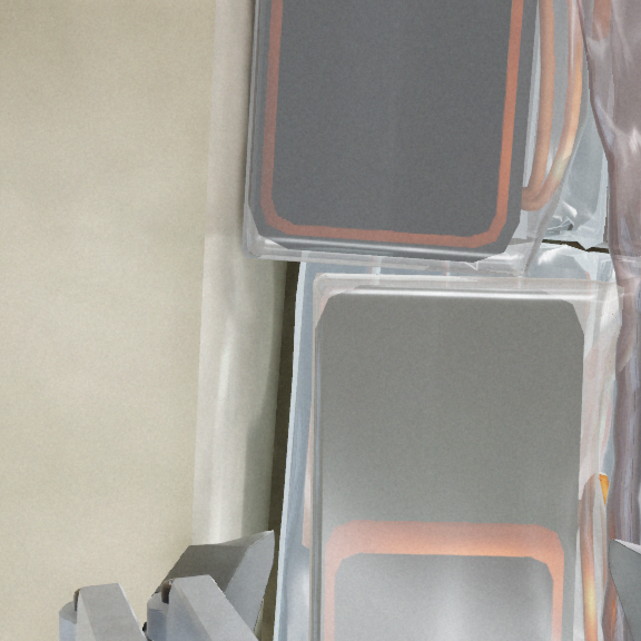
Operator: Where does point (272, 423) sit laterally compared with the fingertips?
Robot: left by 5.4 centimetres
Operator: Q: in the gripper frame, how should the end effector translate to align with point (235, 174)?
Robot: left by 4.8 centimetres; up by 8.6 centimetres
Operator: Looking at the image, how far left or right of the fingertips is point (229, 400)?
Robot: left by 5.2 centimetres
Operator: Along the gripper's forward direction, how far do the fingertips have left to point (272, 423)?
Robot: 10.2 centimetres
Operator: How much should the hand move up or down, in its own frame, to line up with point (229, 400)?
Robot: up by 3.0 centimetres
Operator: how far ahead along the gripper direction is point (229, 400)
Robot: 2.0 centimetres
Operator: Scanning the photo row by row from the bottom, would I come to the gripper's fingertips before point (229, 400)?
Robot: yes
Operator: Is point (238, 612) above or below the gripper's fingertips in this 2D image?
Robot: below
